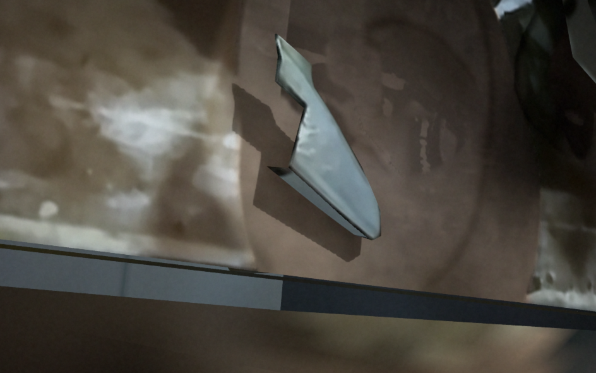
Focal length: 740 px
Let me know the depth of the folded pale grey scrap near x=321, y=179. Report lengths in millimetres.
341
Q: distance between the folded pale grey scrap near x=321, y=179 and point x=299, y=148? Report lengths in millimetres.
19
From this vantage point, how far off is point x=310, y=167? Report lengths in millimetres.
336
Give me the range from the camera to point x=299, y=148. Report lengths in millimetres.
332
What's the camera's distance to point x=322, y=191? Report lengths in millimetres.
341
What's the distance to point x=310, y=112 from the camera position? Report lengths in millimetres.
335
